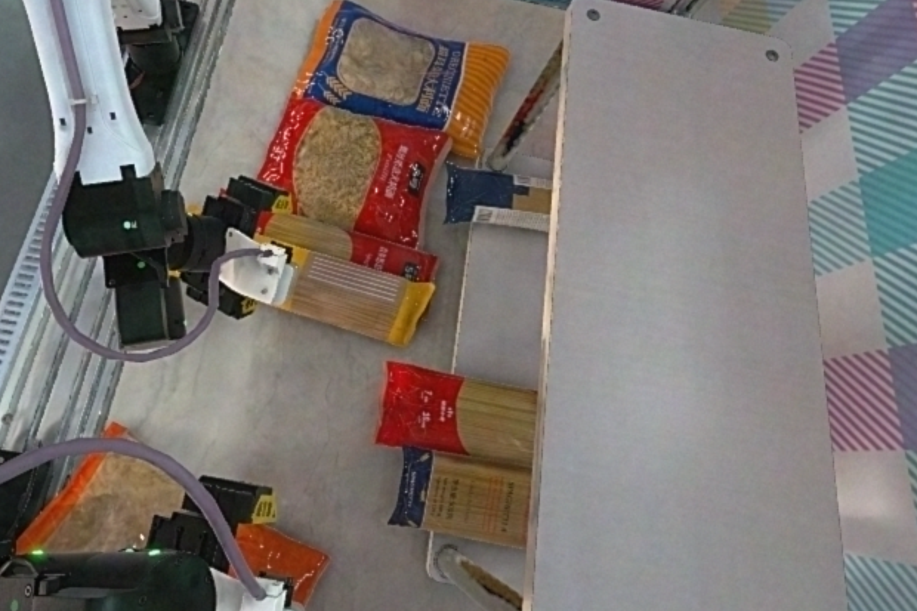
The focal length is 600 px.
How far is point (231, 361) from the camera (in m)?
0.706
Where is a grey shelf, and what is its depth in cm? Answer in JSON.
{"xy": [691, 317], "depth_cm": 42.2}
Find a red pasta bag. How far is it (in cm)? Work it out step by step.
Pixel: (340, 153)
Endpoints: (269, 145), (430, 190)
Size in the image = √((430 − 269)² + (190 − 145)²) = 167 px
Physical size ≈ 22.4 cm
Depth = focal length × physical size / size in the image = 600 × 22.4 / 167 = 80.5 cm
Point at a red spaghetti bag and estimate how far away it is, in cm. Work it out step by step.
Pixel: (457, 419)
Endpoints: (451, 452), (461, 375)
Size in the image = √((461 − 451)² + (452 − 375)²) = 78 px
Physical size ≈ 7.9 cm
Depth = focal length × physical size / size in the image = 600 × 7.9 / 78 = 60.8 cm
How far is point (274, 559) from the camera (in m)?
0.614
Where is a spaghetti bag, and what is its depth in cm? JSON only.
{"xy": [475, 506], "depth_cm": 59.7}
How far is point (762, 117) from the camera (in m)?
0.492
